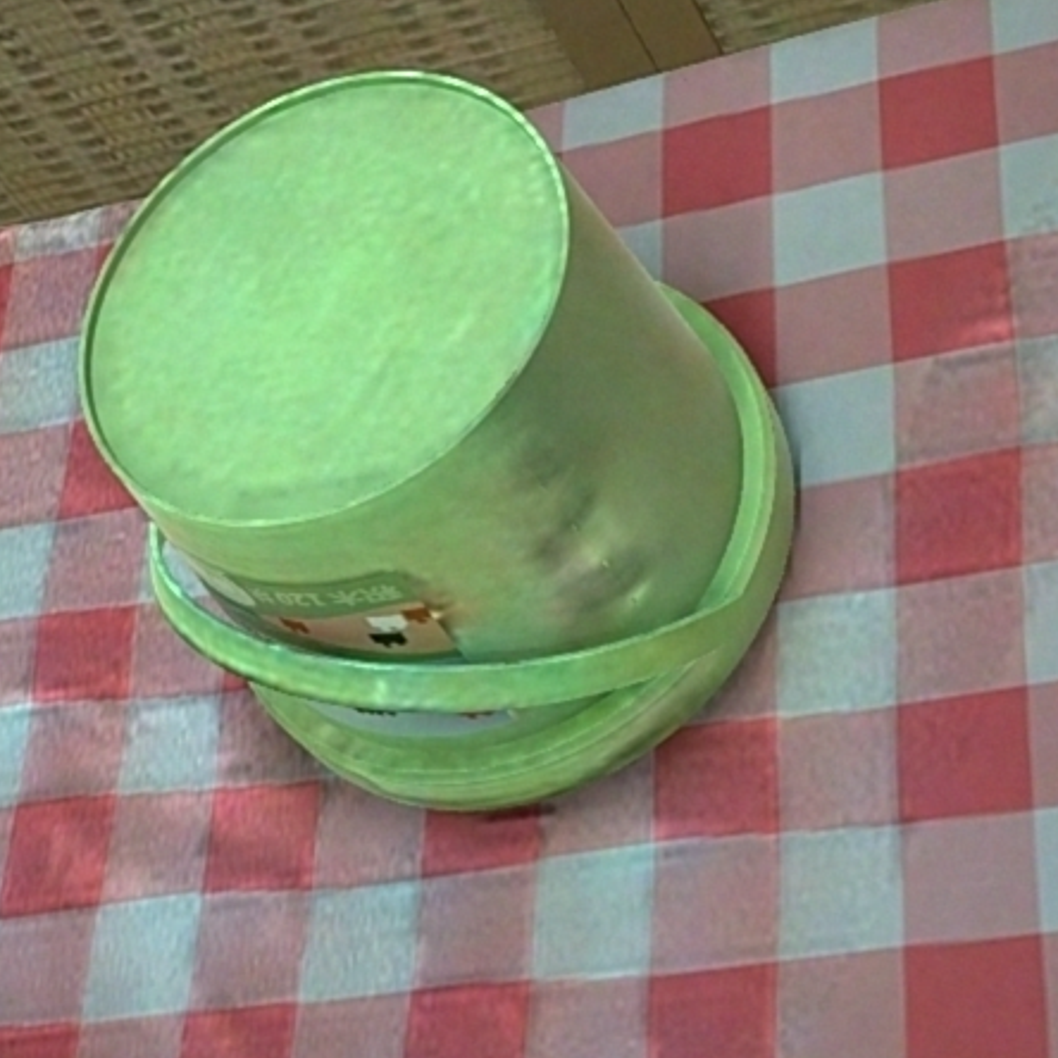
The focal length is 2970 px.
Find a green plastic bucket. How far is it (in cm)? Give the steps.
Pixel: (303, 368)
Endpoints: (262, 106), (551, 726)
Apparent size = √((551 − 262)² + (726 − 106)²) = 684 px
Real size ≈ 16.1 cm
Distance from the camera = focal length × real size / apparent size = 2970 × 16.1 / 684 = 69.9 cm
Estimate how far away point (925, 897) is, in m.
0.66
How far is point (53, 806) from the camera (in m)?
0.77
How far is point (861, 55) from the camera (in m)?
0.79
